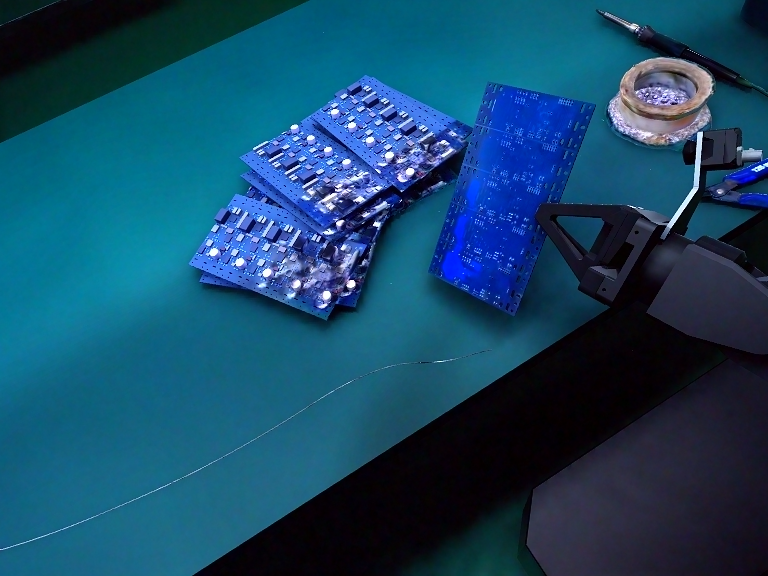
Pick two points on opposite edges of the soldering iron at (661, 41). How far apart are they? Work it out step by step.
Actual size ≈ 22.8 cm
Opposite edges: (596, 11), (748, 81)
Size in the image = √((748 − 596)² + (81 − 11)²) = 167 px
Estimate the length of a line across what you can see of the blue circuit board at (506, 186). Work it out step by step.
Actual size ≈ 18.7 cm
Opposite edges: (466, 291), (542, 93)
Size in the image = √((542 − 466)² + (291 − 93)²) = 212 px
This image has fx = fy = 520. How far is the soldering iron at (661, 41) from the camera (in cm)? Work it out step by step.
Distance from the camera = focal length × actual size / size in the image = 520 × 22.8 / 167 = 71.0 cm
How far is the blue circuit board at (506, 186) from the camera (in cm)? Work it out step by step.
Distance from the camera = focal length × actual size / size in the image = 520 × 18.7 / 212 = 45.9 cm
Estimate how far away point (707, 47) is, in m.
0.69
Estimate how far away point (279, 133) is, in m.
0.72
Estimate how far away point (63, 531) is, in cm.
47.0
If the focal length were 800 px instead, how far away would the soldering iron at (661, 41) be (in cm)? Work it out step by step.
Distance from the camera = focal length × actual size / size in the image = 800 × 22.8 / 167 = 109.2 cm
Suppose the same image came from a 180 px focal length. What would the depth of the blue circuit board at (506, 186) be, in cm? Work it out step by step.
Distance from the camera = focal length × actual size / size in the image = 180 × 18.7 / 212 = 15.9 cm
